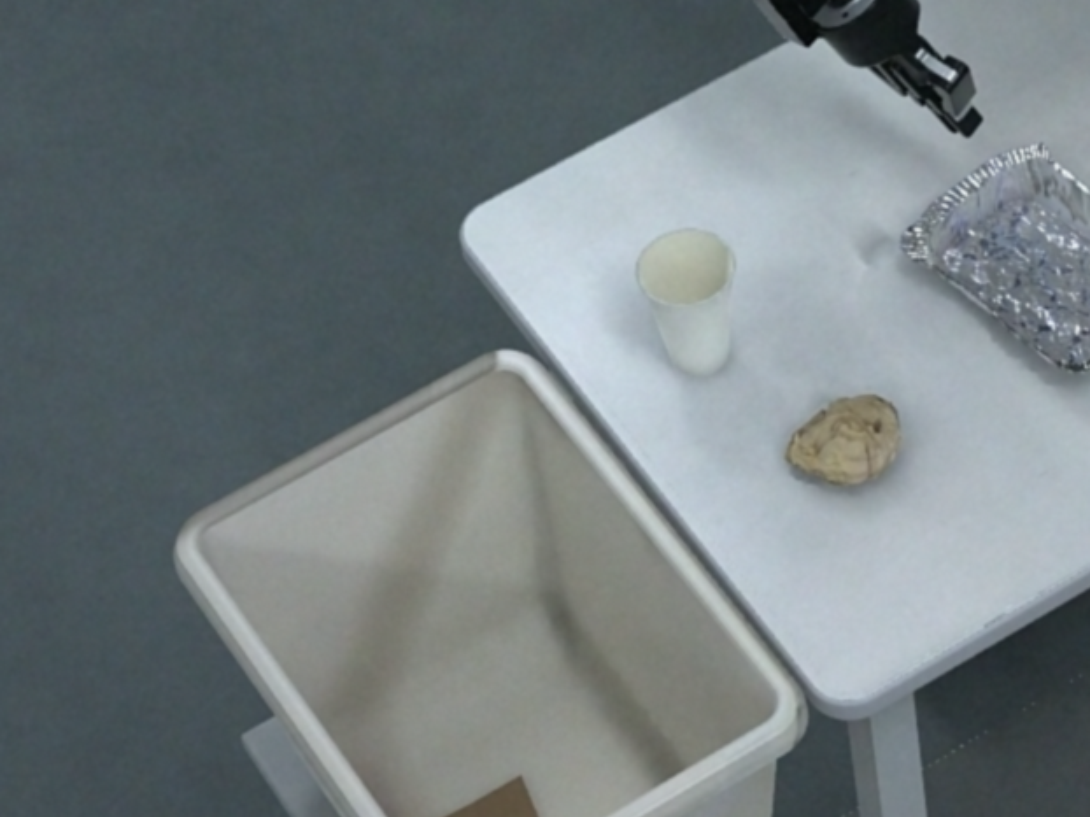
breadth of the white paper cup - 0.06m
the crumpled beige paper at pixel (824,440)_width - 0.09m
camera range to the beige dustbin - 3.56m
the white paper cup depth from viewpoint - 3.44m
